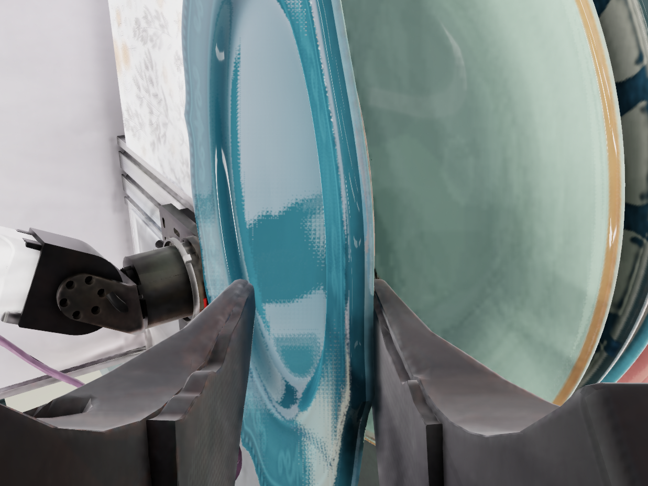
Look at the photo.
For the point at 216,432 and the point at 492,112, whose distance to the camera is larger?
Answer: point at 492,112
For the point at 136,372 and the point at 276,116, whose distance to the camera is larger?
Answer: point at 276,116
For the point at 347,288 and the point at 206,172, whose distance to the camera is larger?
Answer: point at 206,172
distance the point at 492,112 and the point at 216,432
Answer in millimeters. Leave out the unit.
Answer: 114
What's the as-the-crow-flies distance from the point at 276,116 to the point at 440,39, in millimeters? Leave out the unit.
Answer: 52
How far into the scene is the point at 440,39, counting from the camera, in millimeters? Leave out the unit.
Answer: 182
